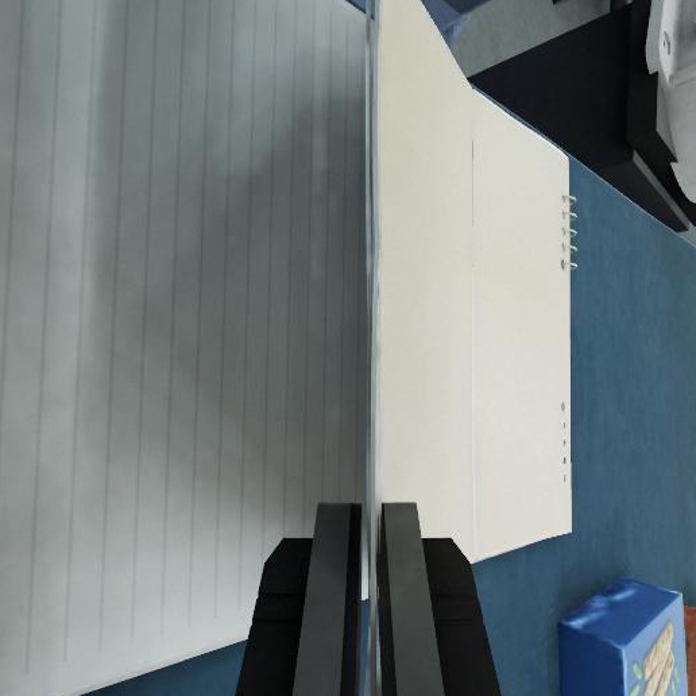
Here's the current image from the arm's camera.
Which is at less depth: the point at (484, 224) or the point at (356, 89)?
=> The point at (356, 89)
How far is the point at (567, 170) from me, looking through this camera? A rough figure will do.
=> Approximately 33cm
Order the point at (35, 221) and the point at (343, 23) by distance to the camera: which is closest?
=> The point at (35, 221)
is the point at (394, 479) nearer to camera compared to the point at (49, 15)
=> No
what's the real distance the point at (394, 479) to the point at (567, 170)
A rough figure will do.
=> Approximately 24cm
